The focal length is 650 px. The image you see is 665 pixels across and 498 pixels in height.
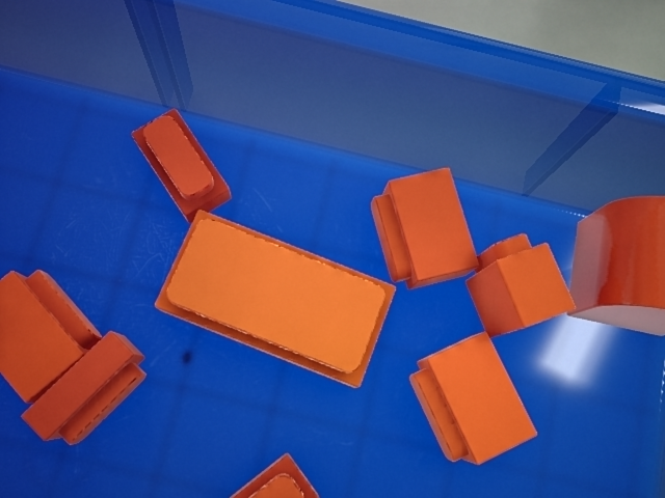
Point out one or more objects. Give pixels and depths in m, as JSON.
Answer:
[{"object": "small orange block", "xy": [73, 392], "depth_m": 0.173}, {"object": "long orange block", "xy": [297, 314], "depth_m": 0.183}]

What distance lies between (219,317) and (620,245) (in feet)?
0.371

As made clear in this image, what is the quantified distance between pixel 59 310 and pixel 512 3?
0.595ft

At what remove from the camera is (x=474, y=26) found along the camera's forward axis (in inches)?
8.97

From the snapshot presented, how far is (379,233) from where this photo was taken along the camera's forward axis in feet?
0.653

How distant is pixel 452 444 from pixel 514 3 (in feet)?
0.504

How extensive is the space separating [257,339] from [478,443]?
0.221 feet

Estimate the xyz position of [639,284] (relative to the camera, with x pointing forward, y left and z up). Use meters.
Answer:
(0.173, -0.082, -0.010)

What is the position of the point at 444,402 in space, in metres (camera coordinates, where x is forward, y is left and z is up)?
(0.181, -0.031, -0.043)

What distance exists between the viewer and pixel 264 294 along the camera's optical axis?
0.601 ft

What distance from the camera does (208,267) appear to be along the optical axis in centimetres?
18.4

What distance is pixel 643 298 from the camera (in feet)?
0.564

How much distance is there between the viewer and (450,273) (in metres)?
0.188

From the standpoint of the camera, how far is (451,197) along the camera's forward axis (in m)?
0.192

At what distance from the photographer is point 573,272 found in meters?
0.205
